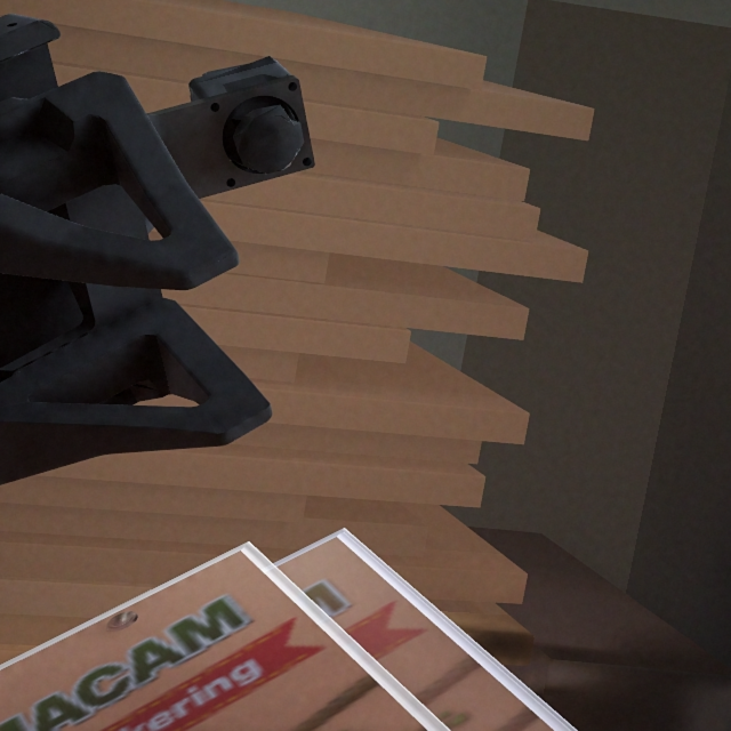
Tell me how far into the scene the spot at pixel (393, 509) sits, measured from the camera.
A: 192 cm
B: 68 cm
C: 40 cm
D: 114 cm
A
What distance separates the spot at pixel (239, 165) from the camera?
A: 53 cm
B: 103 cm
A
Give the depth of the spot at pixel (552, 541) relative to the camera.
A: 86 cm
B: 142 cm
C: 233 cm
C
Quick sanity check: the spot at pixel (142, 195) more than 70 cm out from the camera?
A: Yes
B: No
B
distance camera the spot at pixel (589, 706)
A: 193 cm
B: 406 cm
A
